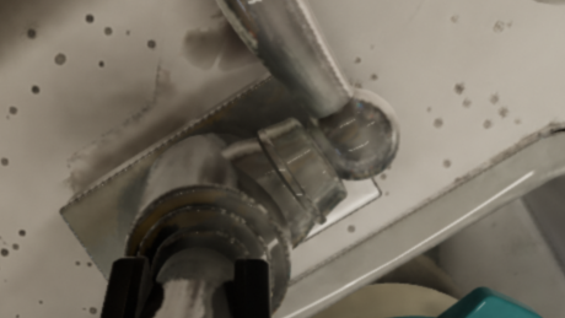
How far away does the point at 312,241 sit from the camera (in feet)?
0.666

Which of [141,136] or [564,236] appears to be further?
[564,236]

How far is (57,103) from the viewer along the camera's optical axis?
188mm

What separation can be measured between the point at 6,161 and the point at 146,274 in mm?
108

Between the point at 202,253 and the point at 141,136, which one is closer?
the point at 202,253

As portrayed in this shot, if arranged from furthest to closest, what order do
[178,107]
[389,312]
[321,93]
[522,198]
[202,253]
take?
[522,198], [389,312], [178,107], [321,93], [202,253]

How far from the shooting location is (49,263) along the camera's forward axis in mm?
200

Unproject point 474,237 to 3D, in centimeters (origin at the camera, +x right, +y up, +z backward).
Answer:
(9.0, -3.7, -27.6)

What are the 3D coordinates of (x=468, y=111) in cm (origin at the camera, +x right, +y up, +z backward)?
(6.2, 1.6, -19.6)

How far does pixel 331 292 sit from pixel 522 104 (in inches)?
3.58

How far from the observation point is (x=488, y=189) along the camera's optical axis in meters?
0.199

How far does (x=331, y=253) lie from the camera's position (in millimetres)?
204

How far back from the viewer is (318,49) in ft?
0.449

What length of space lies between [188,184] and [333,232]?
0.285ft

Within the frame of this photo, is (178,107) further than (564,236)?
No

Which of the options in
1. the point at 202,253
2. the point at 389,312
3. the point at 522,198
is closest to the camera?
the point at 202,253

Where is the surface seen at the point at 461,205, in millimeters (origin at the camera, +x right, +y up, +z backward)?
(60, -16, -200)

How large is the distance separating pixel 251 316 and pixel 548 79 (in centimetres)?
14.3

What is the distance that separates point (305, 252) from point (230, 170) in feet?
0.243

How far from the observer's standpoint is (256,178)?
0.141m

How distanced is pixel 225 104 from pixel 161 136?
3.1 centimetres

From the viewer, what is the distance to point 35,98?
0.614 feet

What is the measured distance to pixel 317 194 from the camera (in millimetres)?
143
